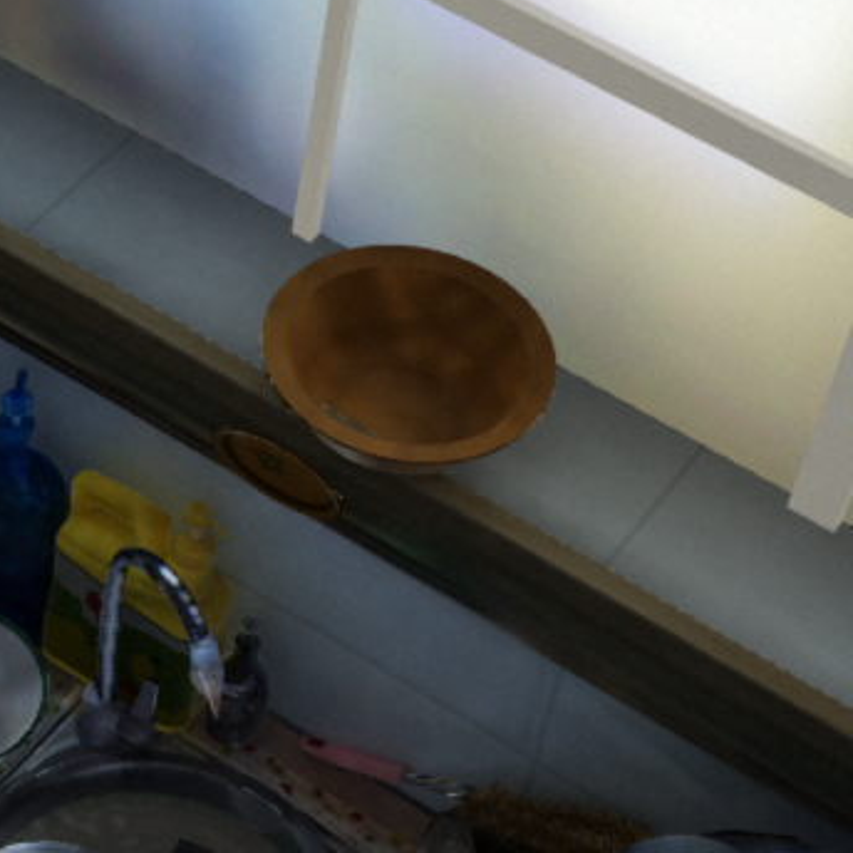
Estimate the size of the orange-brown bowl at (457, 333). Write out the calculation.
Actual size ≈ 24.2 cm
Edges: (262, 359), (554, 359)
Size in pixels = 554 − 262 = 292 px
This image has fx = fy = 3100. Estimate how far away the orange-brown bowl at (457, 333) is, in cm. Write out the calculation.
Depth = focal length × actual size / size in pixels = 3100 × 24.2 / 292 = 256.9 cm
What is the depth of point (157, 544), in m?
2.716
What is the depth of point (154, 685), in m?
2.732
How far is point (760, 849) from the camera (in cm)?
241.7
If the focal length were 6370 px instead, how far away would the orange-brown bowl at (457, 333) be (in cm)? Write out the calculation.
Depth = focal length × actual size / size in pixels = 6370 × 24.2 / 292 = 527.9 cm
